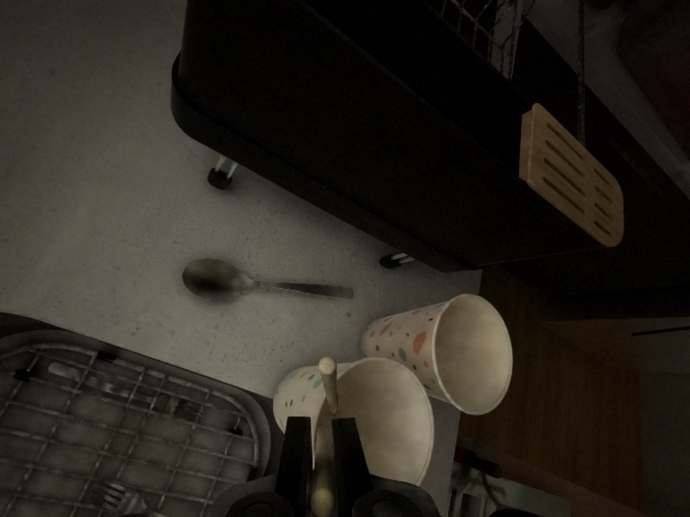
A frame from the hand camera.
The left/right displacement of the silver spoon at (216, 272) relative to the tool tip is 87 mm left.
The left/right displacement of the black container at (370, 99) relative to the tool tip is 24 mm right.
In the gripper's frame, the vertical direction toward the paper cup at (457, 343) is down.
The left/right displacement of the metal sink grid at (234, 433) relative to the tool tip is 119 mm left.
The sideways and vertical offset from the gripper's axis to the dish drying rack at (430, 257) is 99 mm right and 63 mm up.
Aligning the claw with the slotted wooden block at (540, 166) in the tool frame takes 126 mm right and 111 mm up.
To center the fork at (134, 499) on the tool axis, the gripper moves 222 mm left and 222 mm down.
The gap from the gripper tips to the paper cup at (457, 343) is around 248 mm.
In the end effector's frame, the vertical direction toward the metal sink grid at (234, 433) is down.
